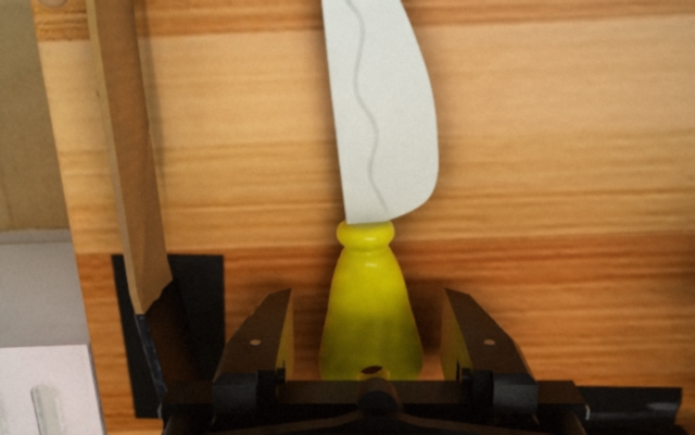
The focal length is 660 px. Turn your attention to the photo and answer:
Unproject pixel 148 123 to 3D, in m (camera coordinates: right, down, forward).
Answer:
(-0.057, -0.027, 0.191)

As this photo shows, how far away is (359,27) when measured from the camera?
0.174 m

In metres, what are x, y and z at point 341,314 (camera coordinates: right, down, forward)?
(-0.002, 0.028, 0.194)

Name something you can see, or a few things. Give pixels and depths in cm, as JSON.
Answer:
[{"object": "knife", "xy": [374, 149], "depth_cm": 18.4}]

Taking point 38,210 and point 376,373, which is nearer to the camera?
point 376,373

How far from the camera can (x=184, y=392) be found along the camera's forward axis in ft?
0.526

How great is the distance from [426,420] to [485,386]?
2.1cm

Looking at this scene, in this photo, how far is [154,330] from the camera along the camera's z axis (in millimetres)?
185

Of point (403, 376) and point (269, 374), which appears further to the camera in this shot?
point (403, 376)

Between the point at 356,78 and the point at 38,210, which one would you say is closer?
the point at 356,78

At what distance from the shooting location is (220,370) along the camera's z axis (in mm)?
153

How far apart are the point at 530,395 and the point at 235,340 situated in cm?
7.2

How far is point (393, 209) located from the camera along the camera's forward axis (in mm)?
190

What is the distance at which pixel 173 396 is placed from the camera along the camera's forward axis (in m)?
0.159

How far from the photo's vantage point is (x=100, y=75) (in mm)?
162

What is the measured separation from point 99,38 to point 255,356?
3.34 inches

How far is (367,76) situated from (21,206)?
204mm

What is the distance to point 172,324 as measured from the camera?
0.648ft
